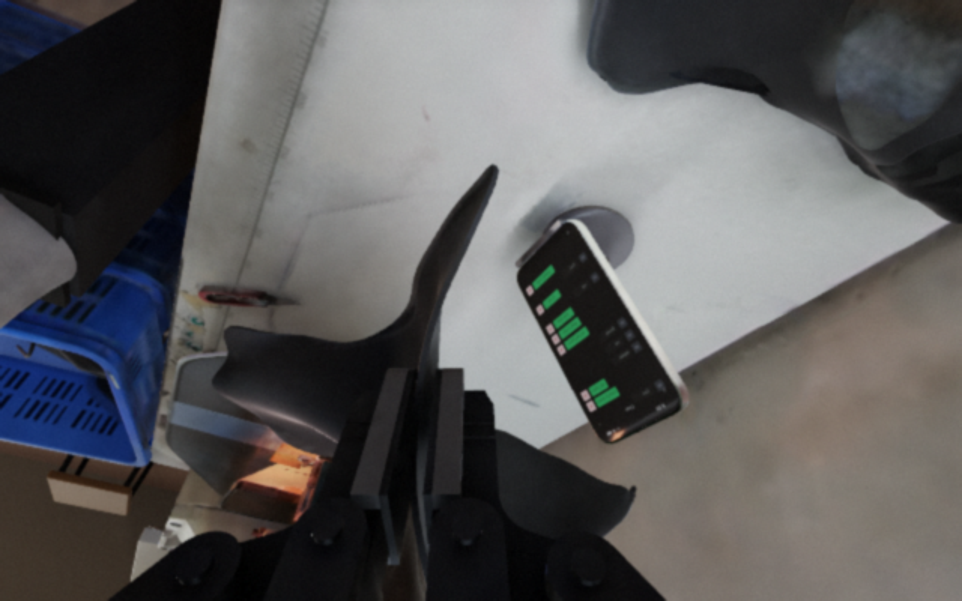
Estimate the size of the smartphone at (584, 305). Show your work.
True span ≈ 15.5 cm
Opposite edges: (548, 239), (649, 426)
Span in pixels = √((649 - 548)² + (426 - 239)²) = 213 px
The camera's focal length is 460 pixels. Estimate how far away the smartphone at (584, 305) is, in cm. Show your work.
Depth = focal length × true span / span in pixels = 460 × 15.5 / 213 = 33.5 cm
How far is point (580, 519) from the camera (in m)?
0.213
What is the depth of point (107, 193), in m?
0.478
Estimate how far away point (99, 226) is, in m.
0.495
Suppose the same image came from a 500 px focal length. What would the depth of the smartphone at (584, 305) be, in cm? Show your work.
Depth = focal length × true span / span in pixels = 500 × 15.5 / 213 = 36.4 cm
